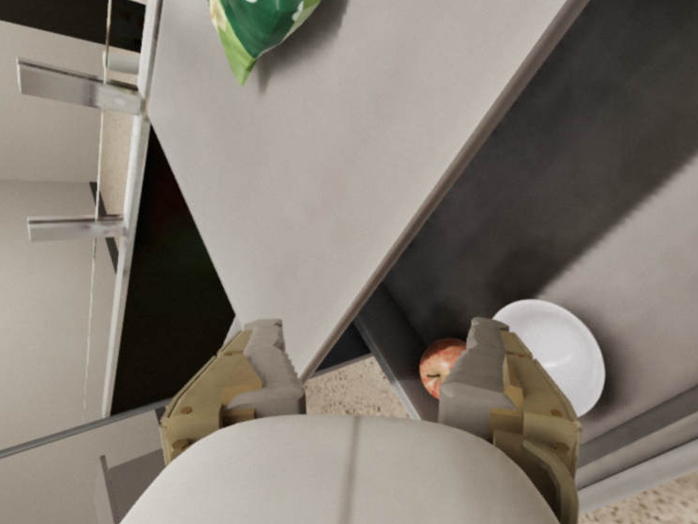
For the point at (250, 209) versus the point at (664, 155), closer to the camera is the point at (664, 155).
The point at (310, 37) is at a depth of 35 cm.
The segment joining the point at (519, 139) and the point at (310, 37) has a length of 25 cm.
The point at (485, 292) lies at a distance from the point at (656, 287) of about 19 cm.
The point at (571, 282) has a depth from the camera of 41 cm.
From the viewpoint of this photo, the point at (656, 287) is 35 cm away.
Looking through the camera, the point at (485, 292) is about 49 cm away.
